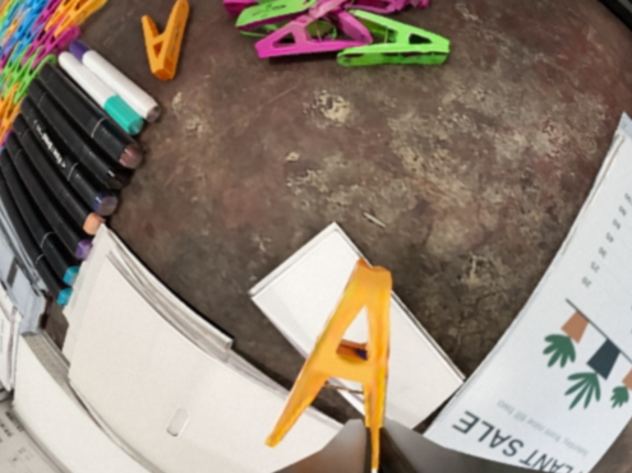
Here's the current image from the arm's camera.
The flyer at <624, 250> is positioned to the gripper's right.
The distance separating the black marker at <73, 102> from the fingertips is 10 inches.
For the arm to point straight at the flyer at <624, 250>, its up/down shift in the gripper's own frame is 2 inches up.
